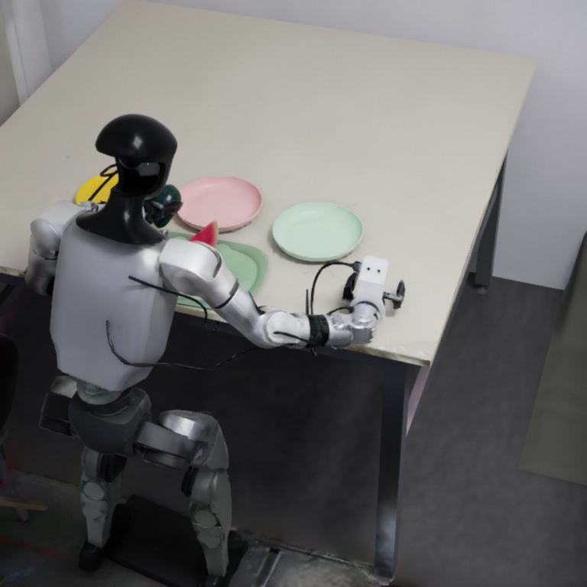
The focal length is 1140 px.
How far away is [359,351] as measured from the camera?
2180 mm

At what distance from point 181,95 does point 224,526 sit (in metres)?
1.09

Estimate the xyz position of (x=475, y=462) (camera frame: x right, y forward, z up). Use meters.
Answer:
(0.471, 2.944, -0.435)

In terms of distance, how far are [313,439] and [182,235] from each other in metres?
0.82

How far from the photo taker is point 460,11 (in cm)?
299.3

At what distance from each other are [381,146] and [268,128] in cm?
28.2

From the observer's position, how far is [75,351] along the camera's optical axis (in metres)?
2.03

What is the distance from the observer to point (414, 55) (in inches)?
118.68

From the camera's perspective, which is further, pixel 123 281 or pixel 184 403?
pixel 184 403

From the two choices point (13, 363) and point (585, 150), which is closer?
point (13, 363)

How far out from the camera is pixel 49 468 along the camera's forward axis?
2.95m

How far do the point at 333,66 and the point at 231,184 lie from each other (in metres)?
0.60

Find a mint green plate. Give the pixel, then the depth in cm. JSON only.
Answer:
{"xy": [304, 226], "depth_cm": 244.8}

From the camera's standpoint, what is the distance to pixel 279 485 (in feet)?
9.50

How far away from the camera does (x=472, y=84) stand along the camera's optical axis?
289.6 centimetres

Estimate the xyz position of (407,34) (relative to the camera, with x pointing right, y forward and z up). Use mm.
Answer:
(307, 3088, 701)

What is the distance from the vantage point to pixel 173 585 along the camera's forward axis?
2.66 meters

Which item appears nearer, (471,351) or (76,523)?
(76,523)
